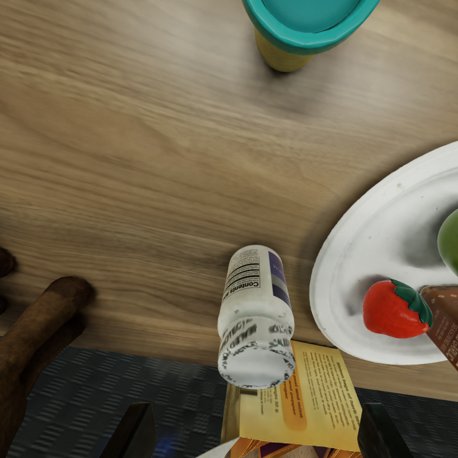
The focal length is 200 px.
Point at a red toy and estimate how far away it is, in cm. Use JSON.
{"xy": [383, 301], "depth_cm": 15.0}
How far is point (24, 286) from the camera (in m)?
0.181
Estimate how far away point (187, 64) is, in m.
0.114
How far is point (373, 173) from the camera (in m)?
0.140
